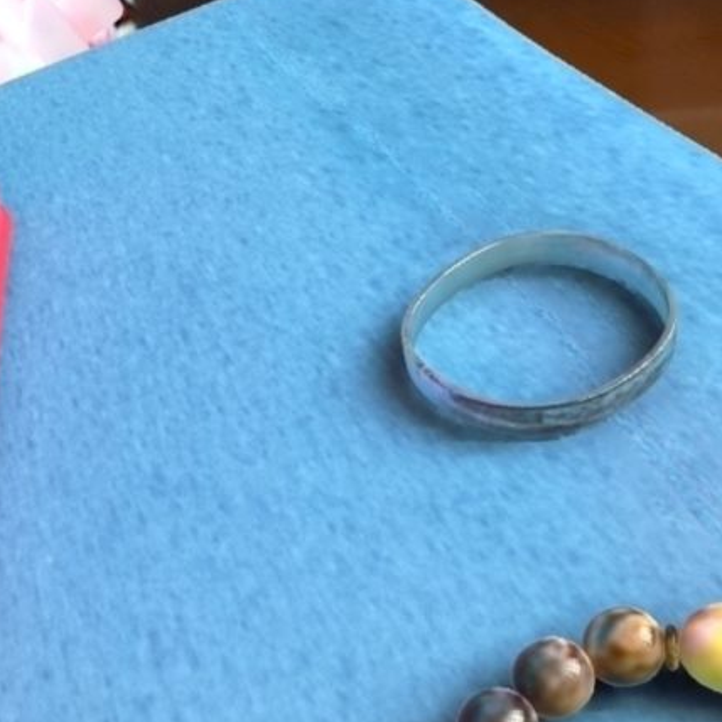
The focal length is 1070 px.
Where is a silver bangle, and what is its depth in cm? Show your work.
Pixel: (461, 404)
Endpoints: (401, 332), (676, 332)
Apparent size = 676 - 401 = 275 px
True size ≈ 5.0 cm
Depth = focal length × true size / apparent size = 1070 × 5.0 / 275 = 19.5 cm
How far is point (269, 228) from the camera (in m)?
0.26
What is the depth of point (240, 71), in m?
0.32
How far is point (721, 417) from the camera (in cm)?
18.3
